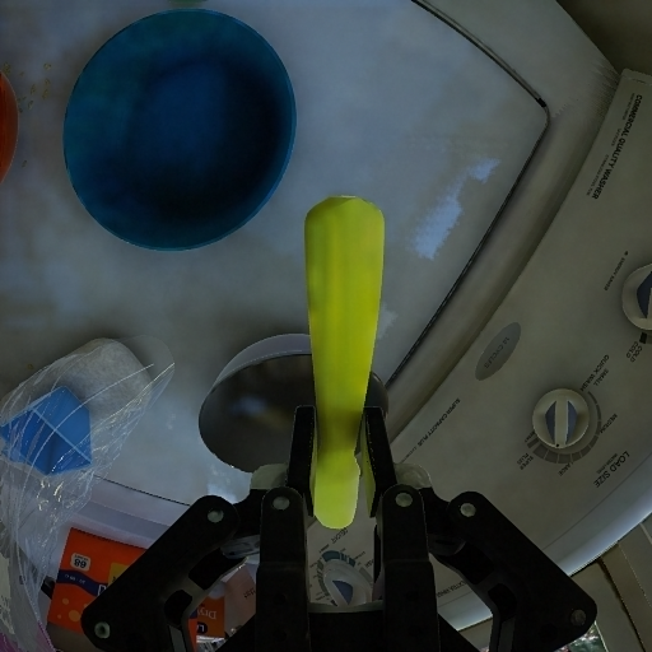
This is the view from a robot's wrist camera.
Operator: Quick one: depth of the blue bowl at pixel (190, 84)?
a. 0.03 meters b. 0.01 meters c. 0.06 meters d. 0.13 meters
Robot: d
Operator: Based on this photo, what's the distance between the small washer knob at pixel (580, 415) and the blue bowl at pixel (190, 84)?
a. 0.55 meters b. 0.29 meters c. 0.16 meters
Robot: b
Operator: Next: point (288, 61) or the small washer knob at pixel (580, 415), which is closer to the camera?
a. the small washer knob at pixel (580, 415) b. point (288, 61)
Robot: b
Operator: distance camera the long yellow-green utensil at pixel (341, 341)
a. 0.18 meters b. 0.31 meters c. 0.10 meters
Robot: c
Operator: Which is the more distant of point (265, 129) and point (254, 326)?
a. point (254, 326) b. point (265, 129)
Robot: a
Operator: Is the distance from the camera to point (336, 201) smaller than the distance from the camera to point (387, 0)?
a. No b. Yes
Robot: b
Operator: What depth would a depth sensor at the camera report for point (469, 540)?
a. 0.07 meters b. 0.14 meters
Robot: a
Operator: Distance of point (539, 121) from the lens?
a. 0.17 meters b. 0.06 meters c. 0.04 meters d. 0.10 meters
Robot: a
